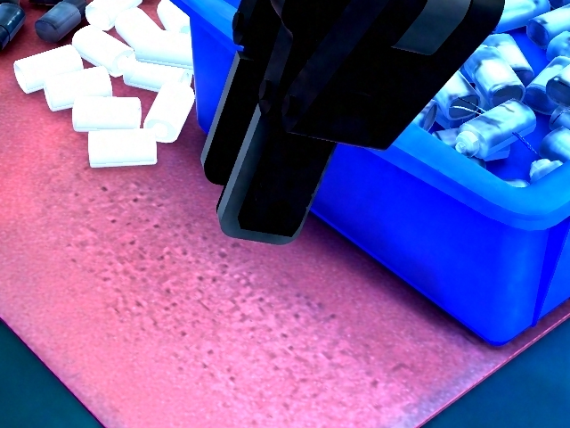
> Between point (x=268, y=259) and point (x=421, y=205), what's the distance in mm? Leave out the unit.
66
> How far back from the lens is the white cylinder at (x=144, y=143) in mm? Leave out the unit.
475
> Tell me how far into the scene point (x=528, y=203) sits, measured from the camera. I need it in mm. Leave out the unit.
363
> Taking 1100 millimetres as the threshold, is point (x=190, y=140) beyond it from the camera? (Y/N)
N
> Which sits in front relative to the camera, point (x=421, y=205) or point (x=359, y=76)?
point (x=359, y=76)
